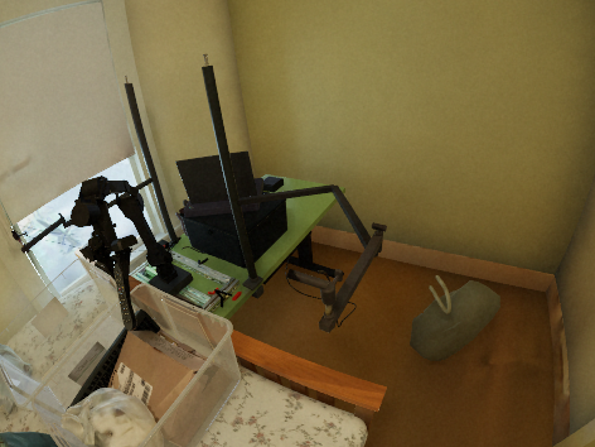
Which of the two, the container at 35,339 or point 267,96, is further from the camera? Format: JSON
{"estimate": "point 267,96"}

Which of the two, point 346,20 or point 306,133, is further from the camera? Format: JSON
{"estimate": "point 306,133"}

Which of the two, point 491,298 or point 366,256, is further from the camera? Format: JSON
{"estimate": "point 491,298"}

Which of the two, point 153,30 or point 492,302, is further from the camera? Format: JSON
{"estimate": "point 153,30"}

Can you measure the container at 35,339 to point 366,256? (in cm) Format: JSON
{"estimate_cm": 122}

